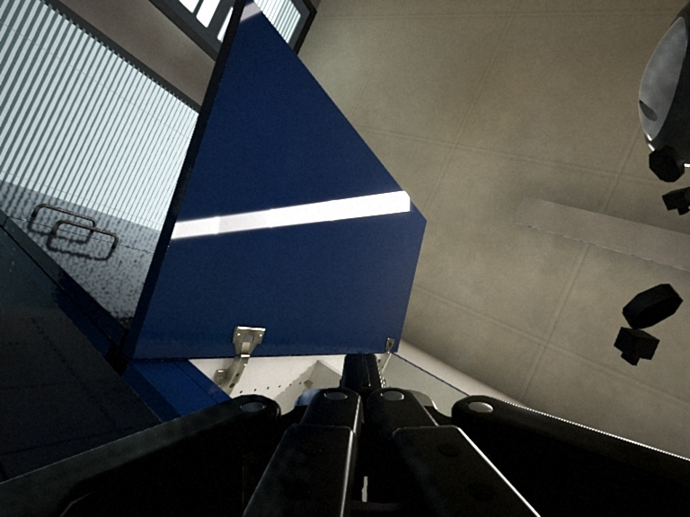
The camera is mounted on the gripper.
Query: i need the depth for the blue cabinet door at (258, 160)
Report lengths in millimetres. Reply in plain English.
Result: Around 458 millimeters.
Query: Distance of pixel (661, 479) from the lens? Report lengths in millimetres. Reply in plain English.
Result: 50 millimeters from the camera.
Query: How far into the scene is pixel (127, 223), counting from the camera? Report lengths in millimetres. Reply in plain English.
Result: Around 1105 millimeters.
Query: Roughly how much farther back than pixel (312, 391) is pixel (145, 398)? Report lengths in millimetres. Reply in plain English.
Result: Looks like 242 millimeters.
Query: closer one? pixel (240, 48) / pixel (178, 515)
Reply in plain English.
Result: I'd say pixel (178, 515).
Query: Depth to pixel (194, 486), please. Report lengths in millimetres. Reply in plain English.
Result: Approximately 68 millimeters.
